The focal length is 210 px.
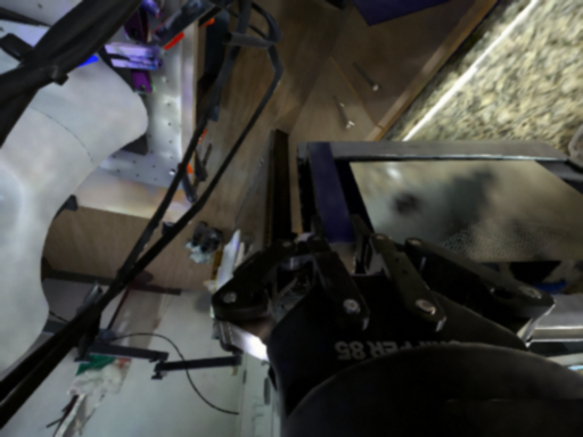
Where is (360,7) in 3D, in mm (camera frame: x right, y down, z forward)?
(117, -360, 354)

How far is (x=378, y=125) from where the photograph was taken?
0.45 metres

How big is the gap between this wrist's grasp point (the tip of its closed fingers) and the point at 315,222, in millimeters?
25

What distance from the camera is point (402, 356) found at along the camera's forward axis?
39 millimetres

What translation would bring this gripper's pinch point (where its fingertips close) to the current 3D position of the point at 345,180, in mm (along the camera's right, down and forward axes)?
(31, -53, 81)

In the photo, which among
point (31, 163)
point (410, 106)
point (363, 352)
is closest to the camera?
point (363, 352)

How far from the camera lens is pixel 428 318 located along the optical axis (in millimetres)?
67

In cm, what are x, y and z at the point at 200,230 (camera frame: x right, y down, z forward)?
(-77.2, 10.2, 177.1)

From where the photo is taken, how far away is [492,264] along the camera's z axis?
17.7 centimetres

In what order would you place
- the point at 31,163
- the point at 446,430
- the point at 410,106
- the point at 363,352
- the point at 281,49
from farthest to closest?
the point at 281,49, the point at 410,106, the point at 31,163, the point at 363,352, the point at 446,430

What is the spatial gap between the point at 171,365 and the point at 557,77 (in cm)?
100.9

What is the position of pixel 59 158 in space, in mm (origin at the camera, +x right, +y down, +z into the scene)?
(-263, -68, 235)

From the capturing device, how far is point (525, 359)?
0.04 m

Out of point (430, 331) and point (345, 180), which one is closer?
point (430, 331)

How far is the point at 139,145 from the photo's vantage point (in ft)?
1.33

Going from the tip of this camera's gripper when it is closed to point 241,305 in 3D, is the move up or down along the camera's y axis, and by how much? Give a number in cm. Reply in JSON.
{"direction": "down", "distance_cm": 2.8}

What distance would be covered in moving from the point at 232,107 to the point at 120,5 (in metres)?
1.19

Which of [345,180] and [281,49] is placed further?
[281,49]

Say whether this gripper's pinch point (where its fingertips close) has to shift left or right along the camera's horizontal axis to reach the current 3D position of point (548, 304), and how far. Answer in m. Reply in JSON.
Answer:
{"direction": "right", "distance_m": 0.059}

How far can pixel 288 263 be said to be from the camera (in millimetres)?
118

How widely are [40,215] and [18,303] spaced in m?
0.09

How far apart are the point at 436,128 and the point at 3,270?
54.6 centimetres

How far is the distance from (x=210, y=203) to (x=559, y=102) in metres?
1.66

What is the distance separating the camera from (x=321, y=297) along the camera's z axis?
8.4cm

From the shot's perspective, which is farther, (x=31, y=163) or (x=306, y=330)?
(x=31, y=163)

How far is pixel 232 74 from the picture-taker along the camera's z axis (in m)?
0.99

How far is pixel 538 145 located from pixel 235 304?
46.3 centimetres
